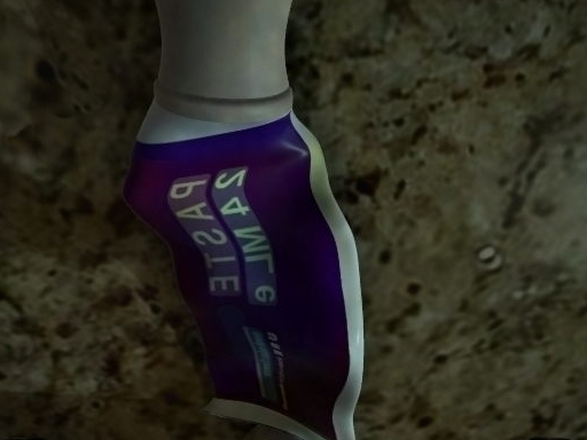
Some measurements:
need distance the surface at [79, 25] to the surface at [171, 199]
In inches, please.
Answer: 2.0 in
Less than 2 in from the camera: is that where the toothpaste tube at [274, 248] is? Return a boolean.
Answer: false
Depth estimate for the surface at [510, 180], please. In inches, please.
Answer: 3.9 in
What's the camera depth reading for the surface at [586, 311], in inches?
Answer: 4.6 in
How far into the scene is the surface at [217, 250], counting from the camera, in inches?
Answer: 3.3 in
How far is the toothpaste tube at [274, 248] from the surface at [581, 158], in inches?
Answer: 3.8 in
Which is closer: the surface at [554, 154], the surface at [171, 199]?
Answer: the surface at [171, 199]
Estimate the camera's range to the surface at [79, 25]. In inches, please.
Answer: 3.3 in
